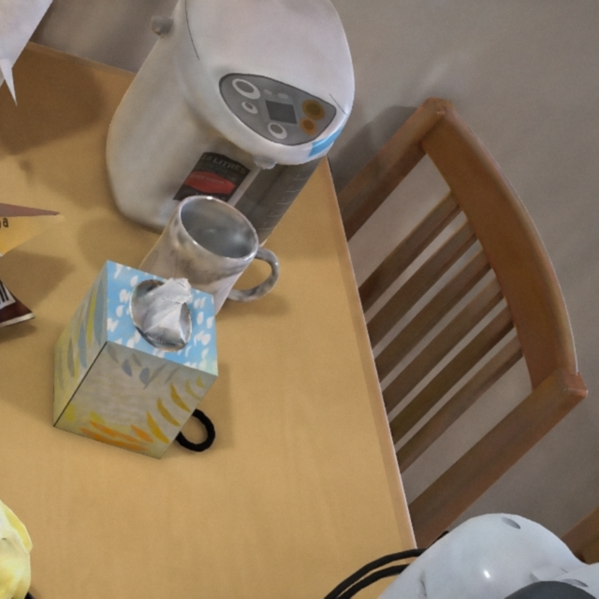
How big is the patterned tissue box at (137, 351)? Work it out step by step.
Actual span ≈ 17.0 cm
Edge pixels: (110, 445), (160, 277)
Apparent span = √((160 − 110)² + (445 − 277)²) = 175 px
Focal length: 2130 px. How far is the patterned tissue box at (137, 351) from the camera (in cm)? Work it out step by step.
Depth = focal length × actual span / apparent span = 2130 × 17.0 / 175 = 206.9 cm
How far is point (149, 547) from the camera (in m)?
2.000
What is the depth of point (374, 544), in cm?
213.7
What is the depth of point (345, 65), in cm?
226.3
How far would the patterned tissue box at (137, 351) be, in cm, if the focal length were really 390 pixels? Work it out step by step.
Depth = focal length × actual span / apparent span = 390 × 17.0 / 175 = 37.9 cm
